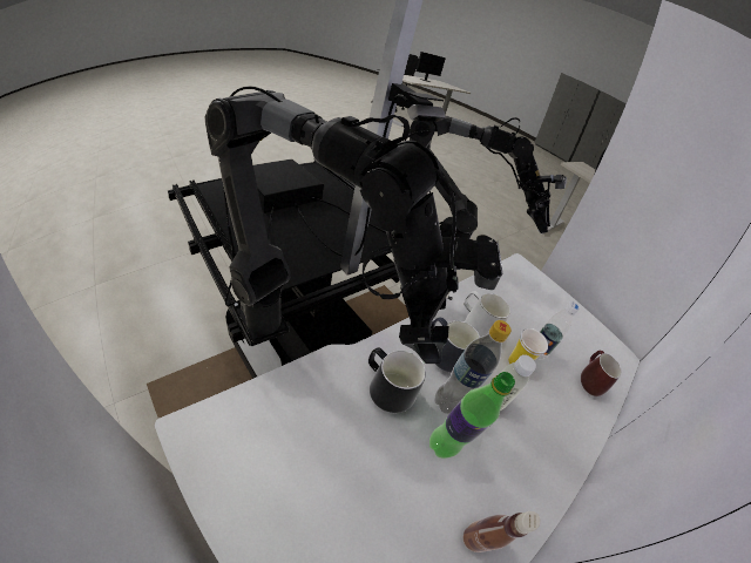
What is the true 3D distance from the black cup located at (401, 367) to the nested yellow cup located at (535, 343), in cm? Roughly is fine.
~34 cm.
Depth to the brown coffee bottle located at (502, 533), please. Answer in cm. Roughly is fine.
~35 cm.
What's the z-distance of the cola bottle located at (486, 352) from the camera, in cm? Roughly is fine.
~49 cm.
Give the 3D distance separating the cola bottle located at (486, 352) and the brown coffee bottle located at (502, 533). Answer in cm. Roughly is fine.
~28 cm.
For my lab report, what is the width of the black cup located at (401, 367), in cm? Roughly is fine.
~10 cm.
